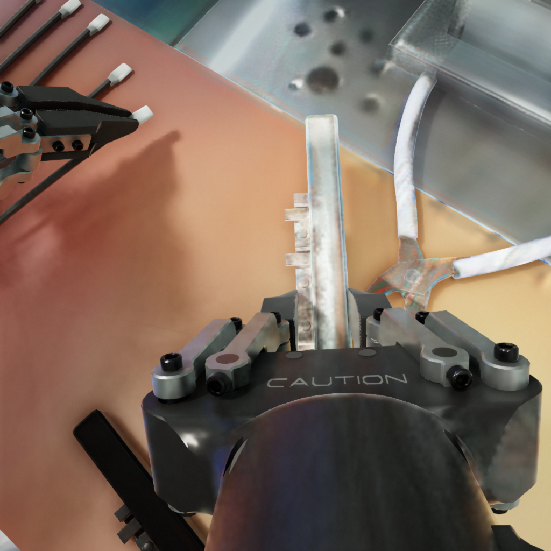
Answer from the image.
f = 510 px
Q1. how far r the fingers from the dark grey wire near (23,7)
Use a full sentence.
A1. Right now, the dark grey wire near (23,7) is 11.5 in from the gripper tips.

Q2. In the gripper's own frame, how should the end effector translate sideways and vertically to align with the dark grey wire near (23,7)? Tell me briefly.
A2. Shift 7.9 in to the left and 6.1 in up.

